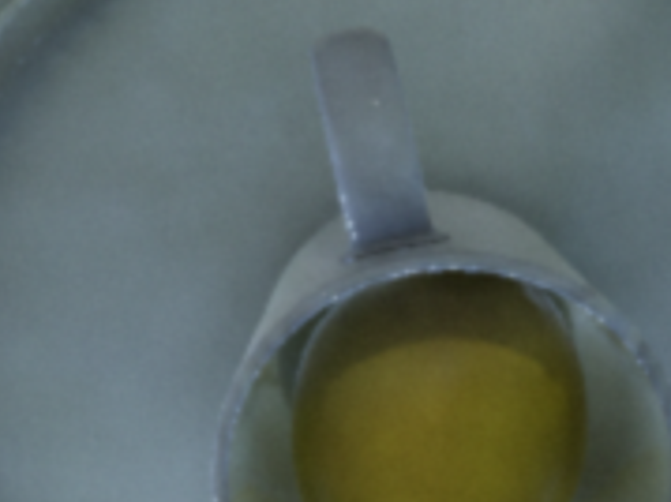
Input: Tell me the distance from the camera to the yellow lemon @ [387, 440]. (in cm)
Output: 27.4
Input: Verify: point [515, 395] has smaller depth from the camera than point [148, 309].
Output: Yes
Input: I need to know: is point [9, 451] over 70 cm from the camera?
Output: No
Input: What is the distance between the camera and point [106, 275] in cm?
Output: 35.8
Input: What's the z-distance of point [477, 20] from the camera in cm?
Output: 34.2
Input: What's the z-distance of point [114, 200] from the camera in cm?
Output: 35.3
